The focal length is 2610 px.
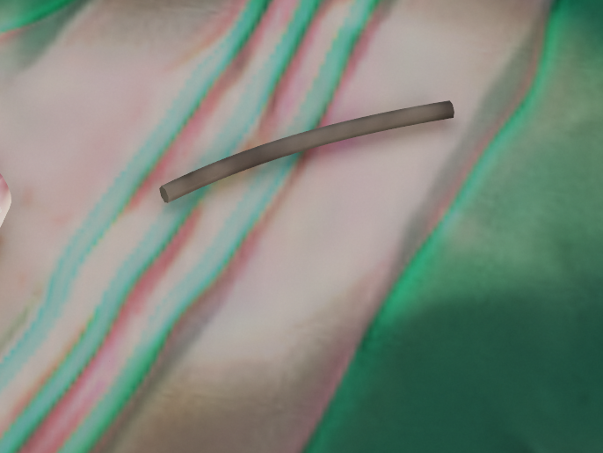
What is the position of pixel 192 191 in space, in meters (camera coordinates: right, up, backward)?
(-0.022, 0.007, -0.521)

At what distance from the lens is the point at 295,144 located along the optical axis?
1.730 ft

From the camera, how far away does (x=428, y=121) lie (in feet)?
1.757

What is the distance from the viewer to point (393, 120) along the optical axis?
53.3 cm

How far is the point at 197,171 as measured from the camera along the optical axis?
521 mm

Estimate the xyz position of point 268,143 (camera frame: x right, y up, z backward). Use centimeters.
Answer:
(-0.7, 1.7, -52.7)

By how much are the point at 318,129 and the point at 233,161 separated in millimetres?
19

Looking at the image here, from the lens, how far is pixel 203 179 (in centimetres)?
52.1

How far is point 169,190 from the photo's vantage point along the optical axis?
51.8 centimetres

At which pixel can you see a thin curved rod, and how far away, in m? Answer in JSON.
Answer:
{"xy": [180, 186], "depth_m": 0.519}

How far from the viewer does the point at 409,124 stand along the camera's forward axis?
534 mm

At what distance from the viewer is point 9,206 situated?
0.503 m

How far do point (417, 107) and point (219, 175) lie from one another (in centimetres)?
4.5
